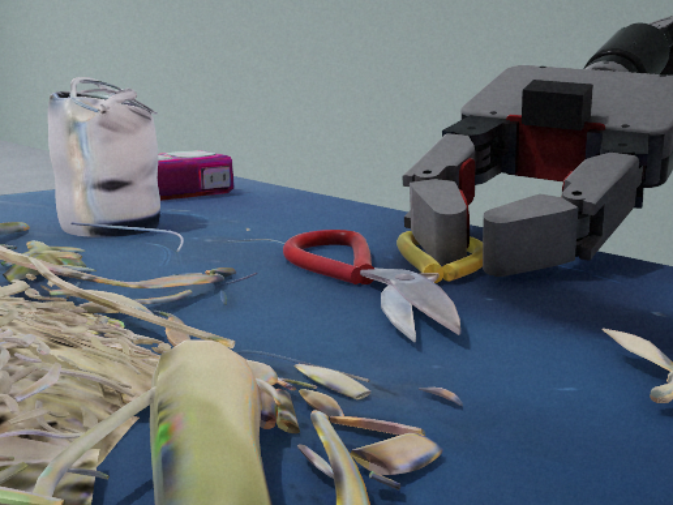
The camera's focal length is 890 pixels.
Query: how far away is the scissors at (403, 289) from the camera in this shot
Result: 457 mm
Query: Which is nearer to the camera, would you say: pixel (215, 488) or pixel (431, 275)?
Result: pixel (215, 488)
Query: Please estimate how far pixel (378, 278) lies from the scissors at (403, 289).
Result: 31 mm
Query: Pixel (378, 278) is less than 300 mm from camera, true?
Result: no
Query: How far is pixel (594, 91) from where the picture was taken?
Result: 657 mm
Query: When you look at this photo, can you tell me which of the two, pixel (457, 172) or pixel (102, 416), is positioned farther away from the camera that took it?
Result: pixel (457, 172)
